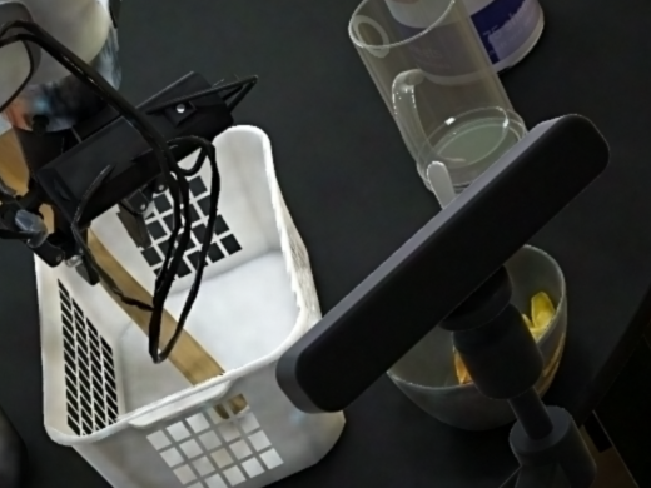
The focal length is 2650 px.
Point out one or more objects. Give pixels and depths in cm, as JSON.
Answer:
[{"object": "white plastic basket", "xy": [168, 463], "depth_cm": 190.1}]

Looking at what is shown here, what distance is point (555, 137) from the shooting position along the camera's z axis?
3.675ft

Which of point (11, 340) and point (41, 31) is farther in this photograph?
point (11, 340)

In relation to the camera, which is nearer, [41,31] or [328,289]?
[41,31]

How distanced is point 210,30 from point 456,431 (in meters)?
0.631

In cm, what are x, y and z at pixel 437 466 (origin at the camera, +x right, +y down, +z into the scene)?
(7.6, 15.0, 178.6)

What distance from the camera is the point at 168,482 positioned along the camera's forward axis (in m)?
1.821

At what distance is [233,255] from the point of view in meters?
2.039

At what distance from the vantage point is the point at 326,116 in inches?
84.47

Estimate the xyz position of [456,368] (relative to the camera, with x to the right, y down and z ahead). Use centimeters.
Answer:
(9.1, 8.7, 184.2)

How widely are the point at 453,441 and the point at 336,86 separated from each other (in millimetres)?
464

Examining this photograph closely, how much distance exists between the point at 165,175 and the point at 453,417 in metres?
0.278

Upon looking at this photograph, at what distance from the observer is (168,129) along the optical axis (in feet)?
5.676

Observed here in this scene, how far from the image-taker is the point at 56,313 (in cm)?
192.4

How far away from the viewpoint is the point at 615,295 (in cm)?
183.9

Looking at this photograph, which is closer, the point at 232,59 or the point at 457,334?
the point at 457,334

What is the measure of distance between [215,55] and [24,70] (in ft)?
2.085

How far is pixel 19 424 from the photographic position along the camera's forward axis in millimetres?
2012
